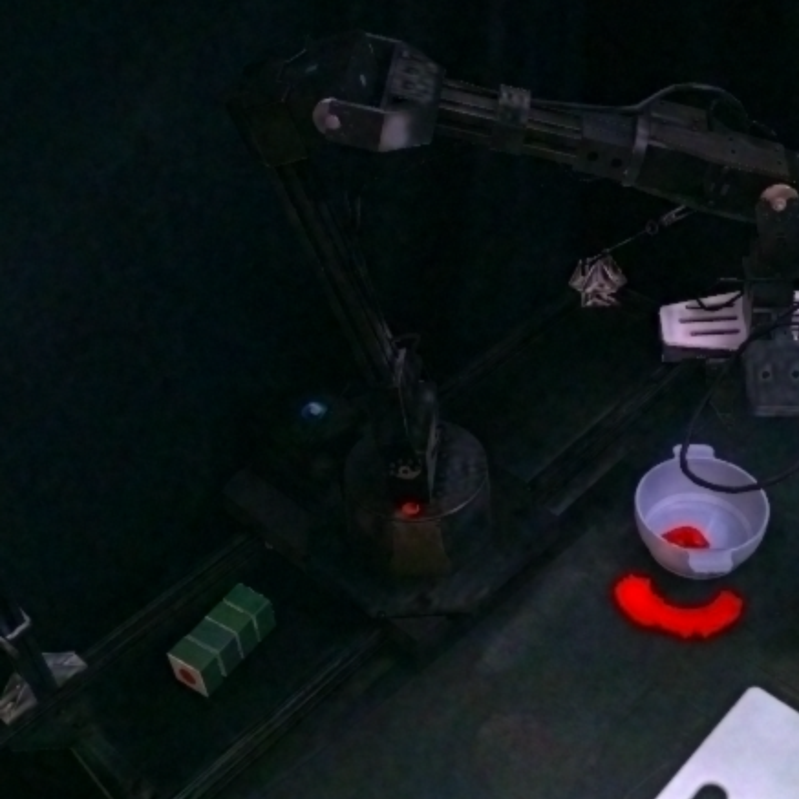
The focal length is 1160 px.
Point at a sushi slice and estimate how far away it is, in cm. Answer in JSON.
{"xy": [191, 660], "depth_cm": 95.7}
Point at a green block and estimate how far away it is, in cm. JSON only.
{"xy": [227, 640], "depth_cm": 97.0}
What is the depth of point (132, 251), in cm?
90.1
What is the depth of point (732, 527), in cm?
108.6
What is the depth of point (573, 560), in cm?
106.7
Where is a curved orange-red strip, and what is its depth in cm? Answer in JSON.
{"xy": [688, 624], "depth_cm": 100.0}
